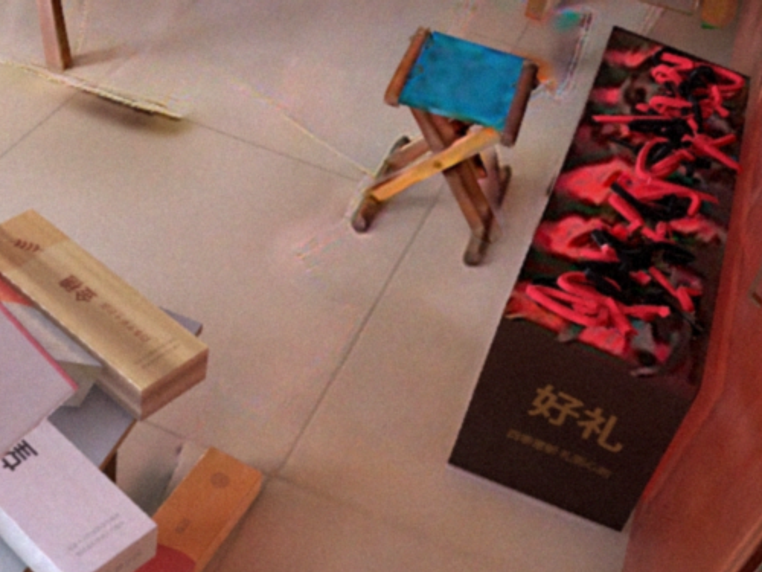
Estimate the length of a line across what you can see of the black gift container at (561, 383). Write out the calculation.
Actual span ~ 26.8 cm
Edge pixels: (530, 245), (713, 315)
Span in pixels = sqrt((713 - 530)**2 + (315 - 245)**2) = 196 px
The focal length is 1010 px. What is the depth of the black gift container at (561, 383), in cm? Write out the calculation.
Depth = focal length * actual span / span in pixels = 1010 * 26.8 / 196 = 138.1 cm
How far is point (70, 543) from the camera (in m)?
0.832
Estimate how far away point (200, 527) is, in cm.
140.3
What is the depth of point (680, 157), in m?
1.660
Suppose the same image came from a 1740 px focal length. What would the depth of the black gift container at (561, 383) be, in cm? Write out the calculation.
Depth = focal length * actual span / span in pixels = 1740 * 26.8 / 196 = 237.9 cm
